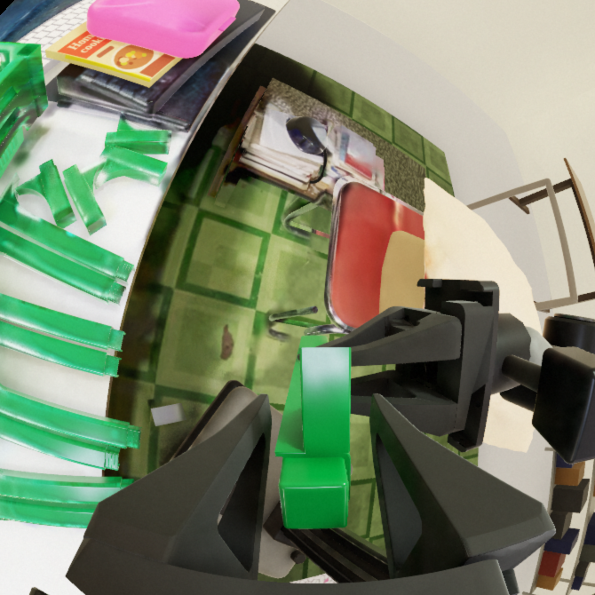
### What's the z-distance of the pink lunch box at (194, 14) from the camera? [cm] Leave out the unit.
19.2

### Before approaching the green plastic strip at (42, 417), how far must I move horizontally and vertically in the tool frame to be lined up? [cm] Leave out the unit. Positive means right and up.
[-21.6, -5.5]

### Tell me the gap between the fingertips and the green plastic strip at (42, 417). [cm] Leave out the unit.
22.4

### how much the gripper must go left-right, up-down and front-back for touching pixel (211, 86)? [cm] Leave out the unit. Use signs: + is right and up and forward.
[-13.3, +20.3, +28.7]

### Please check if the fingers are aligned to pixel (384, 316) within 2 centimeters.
No

